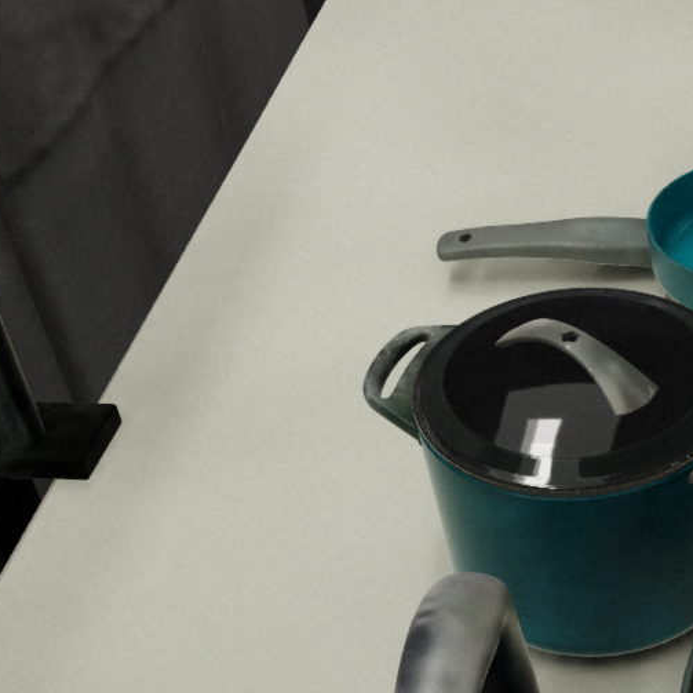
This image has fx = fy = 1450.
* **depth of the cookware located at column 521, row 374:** 48.2 cm
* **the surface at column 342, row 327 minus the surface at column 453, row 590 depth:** 32.4 cm
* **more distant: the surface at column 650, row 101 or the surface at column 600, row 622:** the surface at column 650, row 101
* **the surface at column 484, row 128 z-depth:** 82.2 cm
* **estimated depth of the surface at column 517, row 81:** 86.2 cm
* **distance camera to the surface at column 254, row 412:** 64.7 cm
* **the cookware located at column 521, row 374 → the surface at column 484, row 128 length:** 36.6 cm
